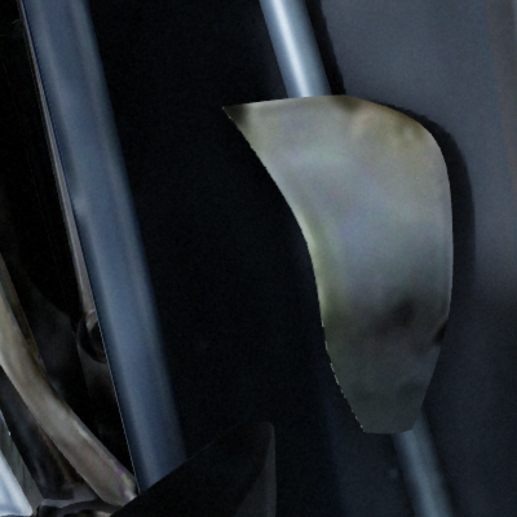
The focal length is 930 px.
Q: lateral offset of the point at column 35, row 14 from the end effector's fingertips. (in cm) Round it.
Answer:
5 centimetres left
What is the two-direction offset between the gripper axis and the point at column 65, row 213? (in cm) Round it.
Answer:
9 centimetres left, 1 centimetre down
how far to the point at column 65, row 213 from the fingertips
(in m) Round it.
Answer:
About 0.19 metres
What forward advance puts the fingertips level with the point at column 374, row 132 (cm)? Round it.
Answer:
About 9 centimetres
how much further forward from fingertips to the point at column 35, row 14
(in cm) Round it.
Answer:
About 4 centimetres
